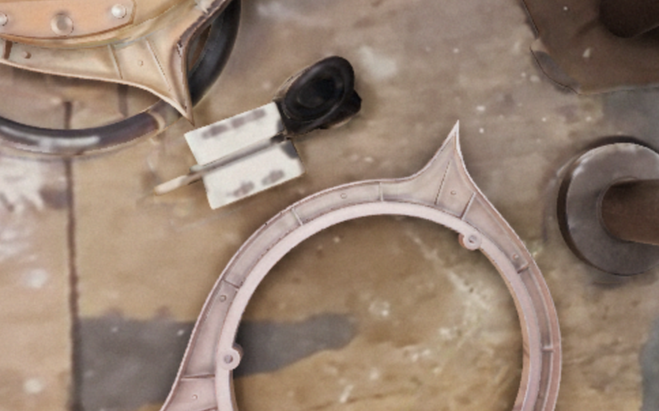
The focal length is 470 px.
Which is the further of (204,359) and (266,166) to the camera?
(204,359)

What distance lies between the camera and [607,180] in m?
0.31

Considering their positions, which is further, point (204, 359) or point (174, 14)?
point (204, 359)

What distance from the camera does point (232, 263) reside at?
30.1 centimetres

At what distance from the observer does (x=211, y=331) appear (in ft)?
1.01

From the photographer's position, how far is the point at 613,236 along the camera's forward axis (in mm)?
308

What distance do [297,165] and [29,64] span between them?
0.17 metres

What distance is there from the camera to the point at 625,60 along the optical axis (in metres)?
0.31

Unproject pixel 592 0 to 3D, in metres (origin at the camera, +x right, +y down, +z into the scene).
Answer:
(0.193, -0.151, 0.312)

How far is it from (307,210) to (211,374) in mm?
116

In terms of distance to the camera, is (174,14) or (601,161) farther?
(601,161)

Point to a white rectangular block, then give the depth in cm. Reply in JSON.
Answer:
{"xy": [259, 157], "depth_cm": 28.6}

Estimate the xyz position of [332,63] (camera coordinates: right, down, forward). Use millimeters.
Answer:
(3, -92, 297)

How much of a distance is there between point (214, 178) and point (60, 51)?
0.12 meters

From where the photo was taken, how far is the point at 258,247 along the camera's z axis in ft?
1.01

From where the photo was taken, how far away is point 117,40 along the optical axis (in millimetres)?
283

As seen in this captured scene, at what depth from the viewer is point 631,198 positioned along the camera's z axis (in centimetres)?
27.7

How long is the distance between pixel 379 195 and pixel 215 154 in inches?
4.09
